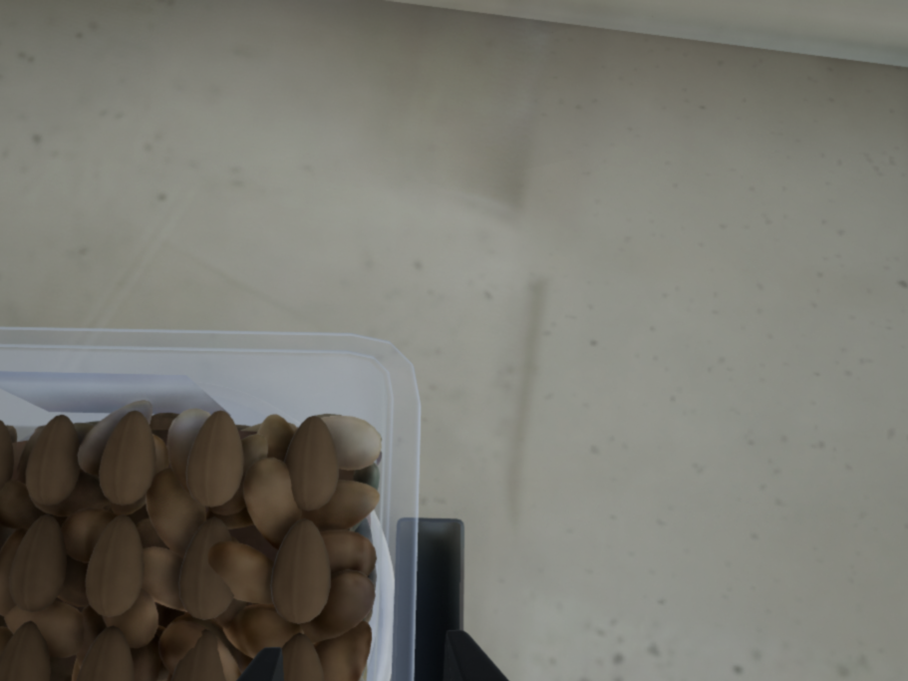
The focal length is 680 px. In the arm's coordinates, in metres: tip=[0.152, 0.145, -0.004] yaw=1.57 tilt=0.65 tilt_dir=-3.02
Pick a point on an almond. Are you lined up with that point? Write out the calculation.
Almond: at (211, 477)
Going straight down, the gripper lands at: (376, 651)
Error right in the picture ≈ -0.041 m
Error up in the picture ≈ 0.038 m
Picture right, in the arm's axes = (cos(yaw), sin(yaw)) = (cos(1.57), sin(1.57)) = (0.001, 1.000)
Picture up, in the arm's axes = (-sin(yaw), cos(yaw)) = (-1.000, 0.001)
Move = error right × picture right + error up × picture up = -0.041 × (0.001, 1.000) + 0.038 × (-1.000, 0.001) = (-0.038, -0.041) m
Goal = tip + move = (0.152, 0.145) + (-0.038, -0.041) = (0.114, 0.104) m
Distance to move = √((-0.038)² + (-0.041)²) = 0.056 m
Lined up (within 0.02 m)? 0.056 ≥ 0.02, so no
